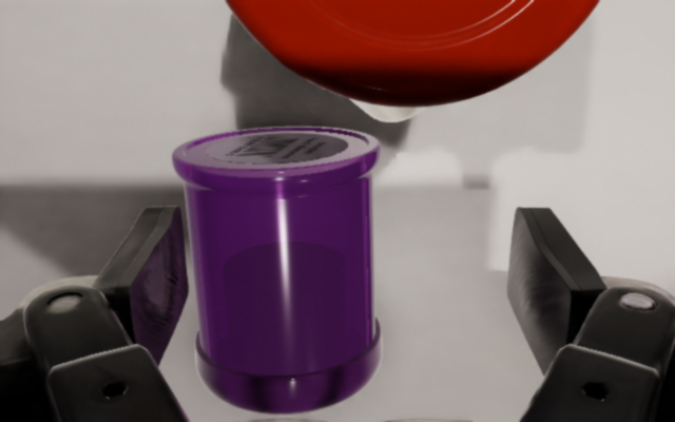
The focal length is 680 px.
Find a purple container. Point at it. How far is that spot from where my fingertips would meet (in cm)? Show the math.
Where the fingertips would meet: pixel (346, 232), depth ≈ 15.4 cm
Purple container: pixel (316, 246), depth ≈ 14.0 cm
Ahead = object depth − fingertip depth = 14.0 − 15.4 = -1.4 cm
Right of the fingertips ≈ -0.6 cm
Down from the fingertips ≈ 0.2 cm
Total distance = √(ahead² + right² + down²) = √((-1.4)² + (-0.6)² + 0.2²) = 1.5 cm
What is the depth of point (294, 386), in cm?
14.7
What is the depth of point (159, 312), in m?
0.127
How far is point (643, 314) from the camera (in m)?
0.098
